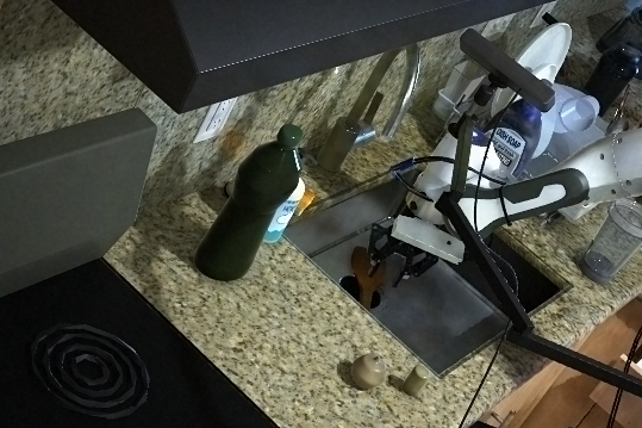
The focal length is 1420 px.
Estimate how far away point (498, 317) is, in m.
2.876
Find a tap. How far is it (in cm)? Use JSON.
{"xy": [332, 153], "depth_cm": 267.2}
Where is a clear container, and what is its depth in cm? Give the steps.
Position in the image: (617, 236)
Opposite edges: (600, 226), (631, 257)
Size in pixels = sqrt((631 - 600)**2 + (257 - 226)**2) = 44 px
Real size ~ 8.6 cm
Distance = focal length * real size / size in pixels = 1420 * 8.6 / 44 = 277.5 cm
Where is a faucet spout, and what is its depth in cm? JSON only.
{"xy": [380, 66], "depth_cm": 257.4}
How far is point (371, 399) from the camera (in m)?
2.240
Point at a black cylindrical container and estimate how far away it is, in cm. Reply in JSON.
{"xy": [619, 61], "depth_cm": 323.3}
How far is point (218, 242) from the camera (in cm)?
225.9
